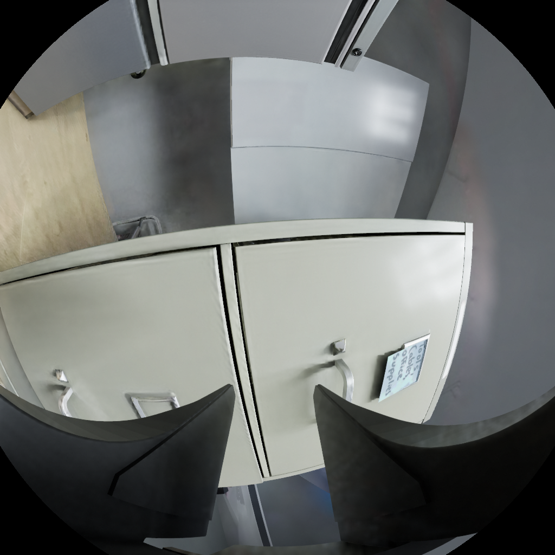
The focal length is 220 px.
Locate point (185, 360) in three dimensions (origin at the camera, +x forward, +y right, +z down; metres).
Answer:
(0.176, -0.081, 0.073)

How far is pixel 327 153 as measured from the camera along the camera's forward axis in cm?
70.2

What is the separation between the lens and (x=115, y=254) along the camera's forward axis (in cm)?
15.4

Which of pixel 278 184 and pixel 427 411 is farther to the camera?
pixel 278 184

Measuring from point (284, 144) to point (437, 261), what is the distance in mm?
628

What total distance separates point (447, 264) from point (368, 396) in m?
0.20

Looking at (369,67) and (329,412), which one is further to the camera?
(369,67)

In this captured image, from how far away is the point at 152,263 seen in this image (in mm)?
155

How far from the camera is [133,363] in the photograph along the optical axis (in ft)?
0.55

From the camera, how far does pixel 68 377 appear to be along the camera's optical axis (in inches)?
6.01

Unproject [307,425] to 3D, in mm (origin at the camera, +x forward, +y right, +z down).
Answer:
(237, 38, 186)

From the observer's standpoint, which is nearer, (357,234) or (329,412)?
(329,412)

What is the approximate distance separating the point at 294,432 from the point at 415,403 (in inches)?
8.61

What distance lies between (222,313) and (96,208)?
682 millimetres

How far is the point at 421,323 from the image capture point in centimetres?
24.1

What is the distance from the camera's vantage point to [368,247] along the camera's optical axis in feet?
0.66

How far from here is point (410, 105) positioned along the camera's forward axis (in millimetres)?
578
